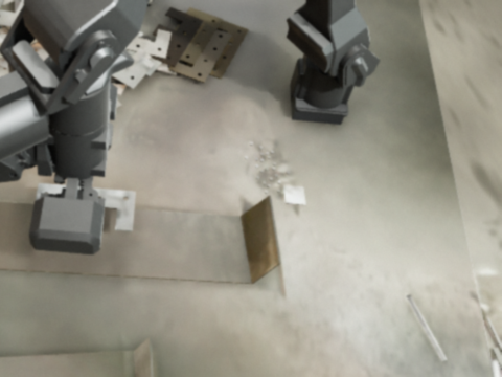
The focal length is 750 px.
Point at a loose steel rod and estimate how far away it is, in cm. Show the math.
Location: (425, 324)
Edge pixels: (407, 295), (444, 361)
Size in the image = sqrt((444 - 407)**2 + (361 - 295)**2) = 76 px
Actual size ~ 7.5 cm
Distance = focal length * actual size / size in the image = 750 * 7.5 / 76 = 74.0 cm
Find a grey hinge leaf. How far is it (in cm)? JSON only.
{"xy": [122, 217], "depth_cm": 76.7}
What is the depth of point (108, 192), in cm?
78.3
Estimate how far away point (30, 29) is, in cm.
56.4
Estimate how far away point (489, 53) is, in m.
1.031
